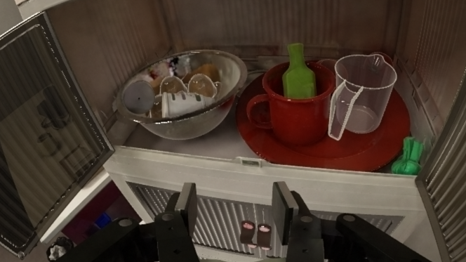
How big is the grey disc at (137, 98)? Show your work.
Actual size: about 4.5 cm
Edges: (124, 105), (153, 90)
Apparent size = sqrt((153 - 124)^2 + (105 - 90)^2) = 33 px
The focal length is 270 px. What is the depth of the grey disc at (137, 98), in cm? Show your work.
Distance = focal length * actual size / apparent size = 270 * 4.5 / 33 = 36.8 cm
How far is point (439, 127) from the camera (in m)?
0.250
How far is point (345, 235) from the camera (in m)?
0.095
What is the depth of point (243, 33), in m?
0.476
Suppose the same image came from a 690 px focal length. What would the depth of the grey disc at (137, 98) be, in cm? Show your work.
Distance = focal length * actual size / apparent size = 690 * 4.5 / 33 = 94.1 cm
